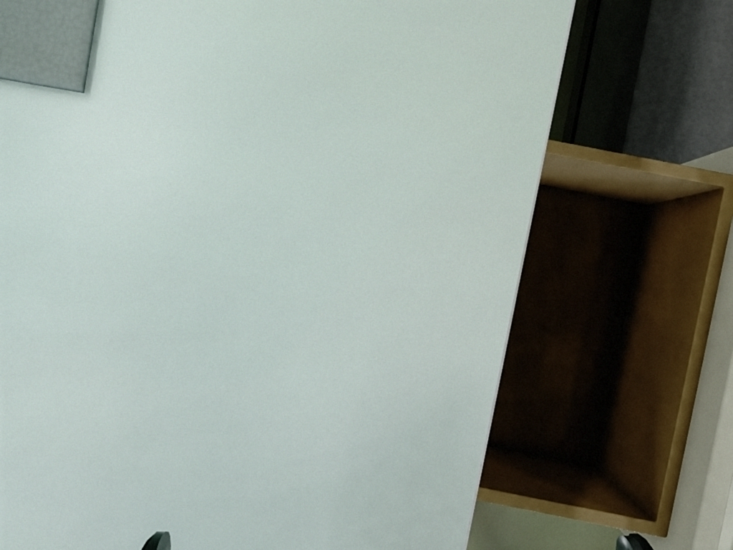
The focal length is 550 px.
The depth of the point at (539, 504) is 0.396 metres.
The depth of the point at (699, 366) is 0.393 metres.
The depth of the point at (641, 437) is 0.436 metres.
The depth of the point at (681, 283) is 0.422 metres.
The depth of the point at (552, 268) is 0.502 metres.
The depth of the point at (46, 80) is 0.162 metres.
